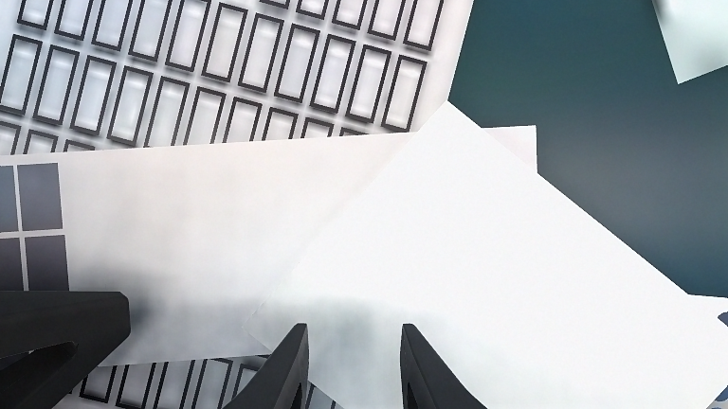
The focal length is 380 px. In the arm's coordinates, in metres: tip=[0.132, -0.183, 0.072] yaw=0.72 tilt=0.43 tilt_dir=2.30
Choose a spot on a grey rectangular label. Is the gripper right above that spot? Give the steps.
Grey rectangular label: at (44, 200)
Going straight down, the gripper lands at: (355, 308)
Gap right in the picture ≈ -0.111 m
Gap up in the picture ≈ 0.039 m
Picture right, in the arm's axes = (cos(yaw), sin(yaw)) = (cos(0.72), sin(0.72)) = (0.752, 0.659)
Picture up, in the arm's axes = (-sin(yaw), cos(yaw)) = (-0.659, 0.752)
Move = gap right * picture right + gap up * picture up = -0.111 * (0.752, 0.659) + 0.039 * (-0.659, 0.752) = (-0.109, -0.044) m
Target = tip + move = (0.132, -0.183) + (-0.109, -0.044) = (0.023, -0.227) m
Length of the move = sqrt((-0.109)^2 + (-0.044)^2) = 0.118 m
Lined up (within 0.02 m)? 0.118 >= 0.02, so no
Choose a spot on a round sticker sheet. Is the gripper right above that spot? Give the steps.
Round sticker sheet: at (714, 306)
Going straight down, the gripper lands at: (355, 308)
Gap right in the picture ≈ 0.136 m
Gap up in the picture ≈ 0.000 m
Picture right, in the arm's axes = (cos(yaw), sin(yaw)) = (cos(0.72), sin(0.72)) = (0.752, 0.659)
Picture up, in the arm's axes = (-sin(yaw), cos(yaw)) = (-0.659, 0.752)
Move = gap right * picture right + gap up * picture up = 0.136 * (0.752, 0.659) + 0.000 * (-0.659, 0.752) = (0.102, 0.090) m
Target = tip + move = (0.132, -0.183) + (0.102, 0.090) = (0.234, -0.093) m
Length of the move = sqrt(0.102^2 + 0.090^2) = 0.136 m
Lined up (within 0.02 m)? 0.136 >= 0.02, so no
